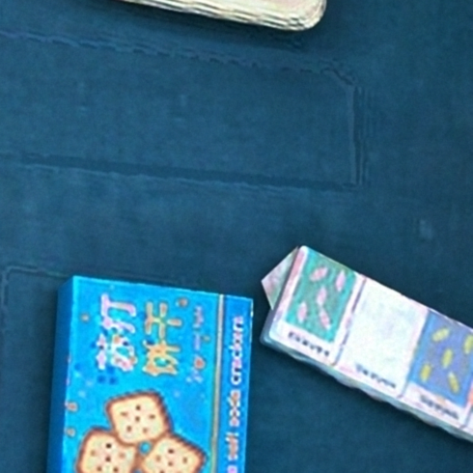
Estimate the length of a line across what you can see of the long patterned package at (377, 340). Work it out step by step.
True size ≈ 8.3 cm
Opposite edges: (354, 388), (400, 294)
Apparent size = sqrt((400 - 354)^2 + (388 - 294)^2) = 105 px
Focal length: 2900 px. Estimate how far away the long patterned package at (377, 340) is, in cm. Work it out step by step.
Distance = focal length * true size / apparent size = 2900 * 8.3 / 105 = 229.2 cm
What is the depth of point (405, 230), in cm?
233.7
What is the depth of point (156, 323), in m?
2.21
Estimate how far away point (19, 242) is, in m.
2.25
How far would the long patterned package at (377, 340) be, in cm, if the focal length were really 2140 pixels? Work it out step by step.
Distance = focal length * true size / apparent size = 2140 * 8.3 / 105 = 169.2 cm
